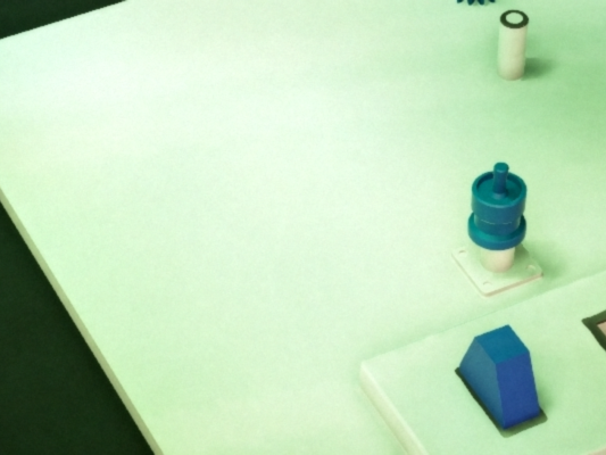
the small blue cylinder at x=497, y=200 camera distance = 24 inches
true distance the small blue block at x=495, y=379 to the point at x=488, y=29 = 6 inches
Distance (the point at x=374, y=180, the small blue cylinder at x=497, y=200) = 2 inches
